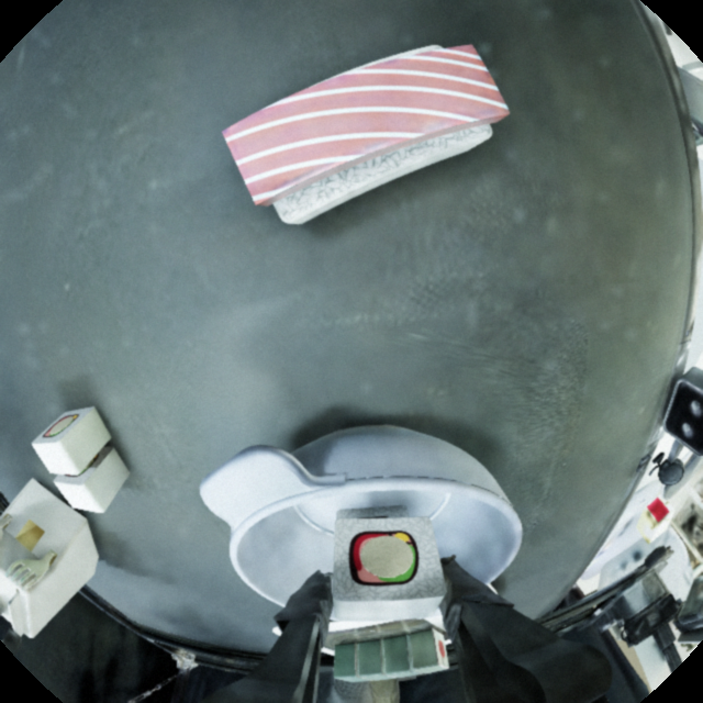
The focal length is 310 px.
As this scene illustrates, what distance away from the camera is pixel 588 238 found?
10.5 cm

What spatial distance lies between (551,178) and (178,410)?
198mm

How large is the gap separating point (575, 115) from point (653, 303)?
0.354 feet

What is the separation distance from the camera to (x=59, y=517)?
0.520ft

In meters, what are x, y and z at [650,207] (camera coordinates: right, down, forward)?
(0.153, -0.074, 0.095)

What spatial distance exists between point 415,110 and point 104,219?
0.130m

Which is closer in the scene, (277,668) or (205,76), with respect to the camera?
(277,668)

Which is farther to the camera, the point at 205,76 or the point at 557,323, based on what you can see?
the point at 557,323

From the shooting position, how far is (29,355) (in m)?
0.123

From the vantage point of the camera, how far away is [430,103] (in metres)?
0.062

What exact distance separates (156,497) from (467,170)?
0.244m

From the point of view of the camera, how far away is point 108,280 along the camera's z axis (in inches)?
4.33

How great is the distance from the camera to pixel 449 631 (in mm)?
75

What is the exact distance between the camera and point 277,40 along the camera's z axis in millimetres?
75

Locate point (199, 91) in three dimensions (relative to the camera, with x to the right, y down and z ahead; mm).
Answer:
(-59, -101, 82)

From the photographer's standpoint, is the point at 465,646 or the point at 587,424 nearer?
the point at 465,646

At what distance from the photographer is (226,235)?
10.6cm
